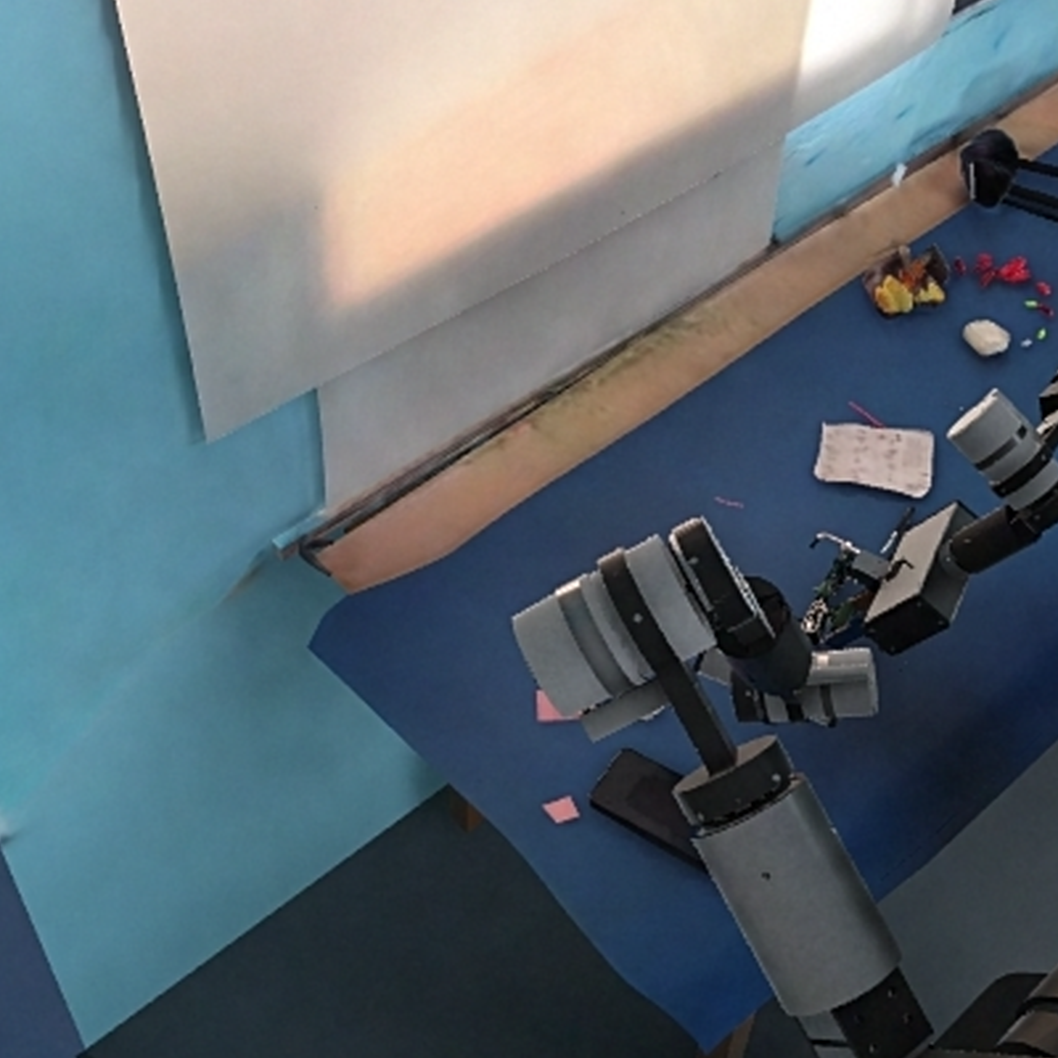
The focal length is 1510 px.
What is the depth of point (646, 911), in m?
1.42
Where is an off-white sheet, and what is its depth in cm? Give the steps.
Pixel: (879, 458)
Endpoints: (820, 453), (930, 465)
Size in the image = √((930 − 820)² + (465 − 453)²) = 111 px
Actual size ≈ 13.2 cm
Depth = focal length × actual size / size in the image = 1510 × 13.2 / 111 = 179.6 cm
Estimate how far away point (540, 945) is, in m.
2.21
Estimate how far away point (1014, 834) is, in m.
2.35
